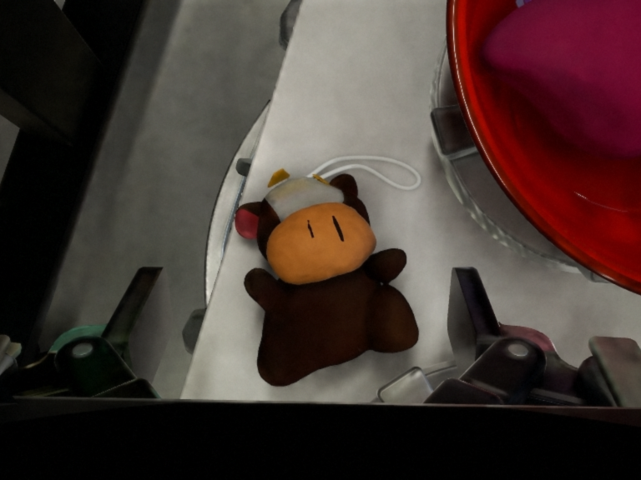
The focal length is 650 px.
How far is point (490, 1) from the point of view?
215 millimetres

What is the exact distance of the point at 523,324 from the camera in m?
0.250

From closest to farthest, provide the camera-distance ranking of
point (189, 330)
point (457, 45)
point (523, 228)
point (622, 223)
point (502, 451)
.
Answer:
point (502, 451) < point (457, 45) < point (622, 223) < point (523, 228) < point (189, 330)

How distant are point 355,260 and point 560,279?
0.092 m

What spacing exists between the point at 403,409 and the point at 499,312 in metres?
0.243

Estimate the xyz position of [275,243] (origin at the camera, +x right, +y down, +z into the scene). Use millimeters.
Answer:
(-15, 1, 213)

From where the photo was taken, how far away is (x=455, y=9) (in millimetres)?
181

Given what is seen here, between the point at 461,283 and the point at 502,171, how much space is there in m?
0.033

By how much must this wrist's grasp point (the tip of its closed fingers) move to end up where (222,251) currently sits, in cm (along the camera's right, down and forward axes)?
(-5.1, -0.5, 16.3)

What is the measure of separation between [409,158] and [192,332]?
0.123m

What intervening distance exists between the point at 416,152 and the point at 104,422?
9.62 inches

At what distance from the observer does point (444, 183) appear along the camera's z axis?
0.255 m

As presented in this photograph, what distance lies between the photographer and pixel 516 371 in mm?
135

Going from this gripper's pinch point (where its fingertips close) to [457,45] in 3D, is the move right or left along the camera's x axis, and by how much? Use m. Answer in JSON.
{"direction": "right", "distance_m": 0.041}

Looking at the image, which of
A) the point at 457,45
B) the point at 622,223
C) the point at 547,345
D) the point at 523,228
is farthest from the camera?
the point at 523,228

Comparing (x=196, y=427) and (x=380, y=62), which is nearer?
(x=196, y=427)

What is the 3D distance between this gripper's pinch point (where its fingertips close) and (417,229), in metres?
0.070

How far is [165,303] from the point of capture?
0.608 ft

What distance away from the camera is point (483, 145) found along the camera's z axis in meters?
0.177

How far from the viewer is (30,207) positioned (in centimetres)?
59.7

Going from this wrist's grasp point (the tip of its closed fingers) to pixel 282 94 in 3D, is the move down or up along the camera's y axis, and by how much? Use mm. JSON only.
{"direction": "up", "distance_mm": 68}

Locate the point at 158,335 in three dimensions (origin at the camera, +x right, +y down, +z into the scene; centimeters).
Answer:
(-4.4, 2.6, 17.8)

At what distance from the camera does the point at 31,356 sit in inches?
23.74

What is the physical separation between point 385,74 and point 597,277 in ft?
0.365

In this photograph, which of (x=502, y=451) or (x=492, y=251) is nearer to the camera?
(x=502, y=451)

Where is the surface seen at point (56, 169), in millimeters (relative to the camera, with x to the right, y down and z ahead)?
(-240, -64, 602)

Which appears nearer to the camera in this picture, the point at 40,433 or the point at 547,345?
the point at 40,433
